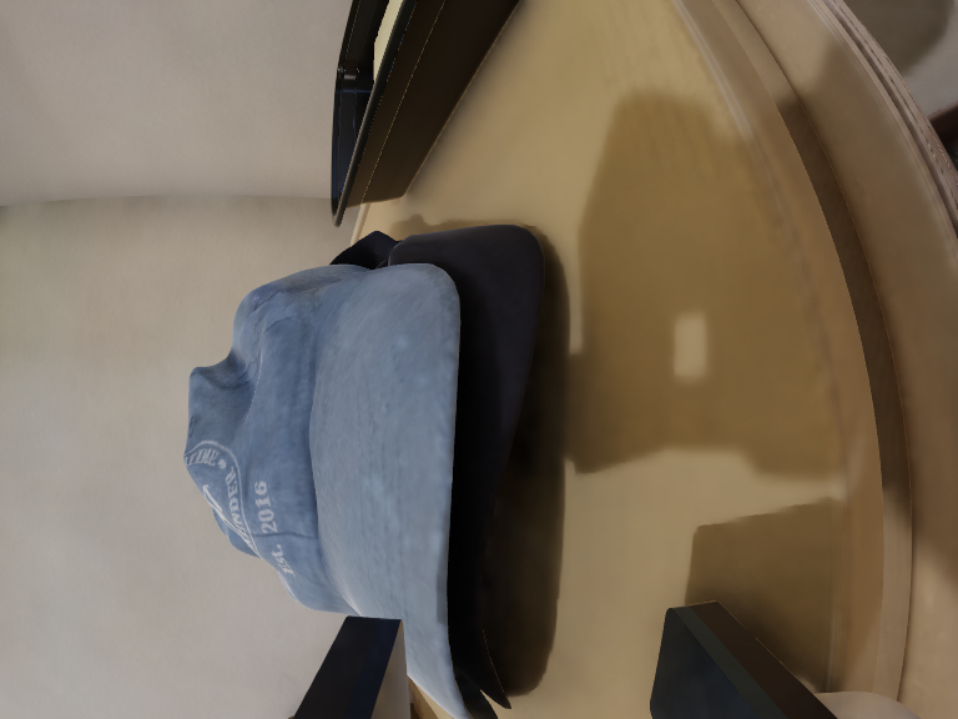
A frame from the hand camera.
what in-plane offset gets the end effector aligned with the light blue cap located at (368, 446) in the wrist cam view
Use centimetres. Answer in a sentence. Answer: Move the gripper 3.3 cm to the left and 2.9 cm up.
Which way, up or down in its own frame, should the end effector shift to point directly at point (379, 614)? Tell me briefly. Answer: You'd move down.
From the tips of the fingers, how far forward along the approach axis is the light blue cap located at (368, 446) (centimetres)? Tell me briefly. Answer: About 3.9 cm, forward only.
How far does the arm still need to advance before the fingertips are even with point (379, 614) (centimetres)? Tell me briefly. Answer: Roughly 3.7 cm.
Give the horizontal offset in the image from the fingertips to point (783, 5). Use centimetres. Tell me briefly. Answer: 6.5 cm to the right to line up with point (783, 5).
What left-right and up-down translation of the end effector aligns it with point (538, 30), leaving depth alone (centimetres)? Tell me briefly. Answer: 1.0 cm to the right and 15.0 cm up.
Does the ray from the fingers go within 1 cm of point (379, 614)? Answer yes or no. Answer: No.
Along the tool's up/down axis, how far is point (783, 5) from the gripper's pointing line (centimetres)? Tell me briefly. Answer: 13.3 cm up.
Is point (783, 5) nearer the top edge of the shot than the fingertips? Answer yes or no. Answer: Yes.
